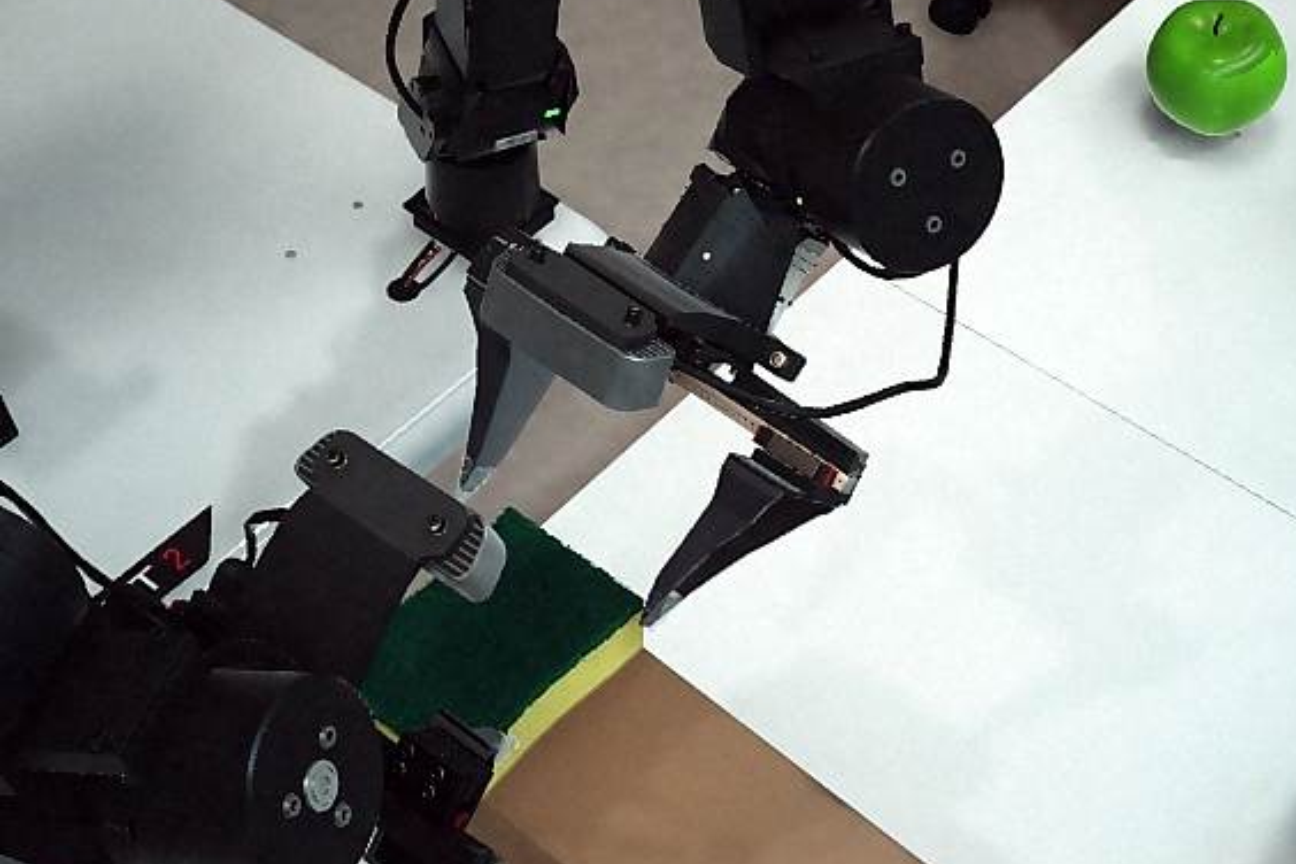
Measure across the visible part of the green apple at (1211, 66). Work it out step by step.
Actual size ≈ 7.8 cm
Edge pixels: (1147, 66), (1286, 66)
Size in pixels = 1286 - 1147 = 139 px
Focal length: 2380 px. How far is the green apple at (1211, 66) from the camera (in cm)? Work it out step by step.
Depth = focal length * actual size / size in pixels = 2380 * 7.8 / 139 = 133.6 cm
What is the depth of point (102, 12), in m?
1.445
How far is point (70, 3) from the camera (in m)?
1.451
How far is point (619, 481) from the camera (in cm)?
121.3
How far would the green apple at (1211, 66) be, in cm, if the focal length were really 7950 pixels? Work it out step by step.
Depth = focal length * actual size / size in pixels = 7950 * 7.8 / 139 = 446.1 cm
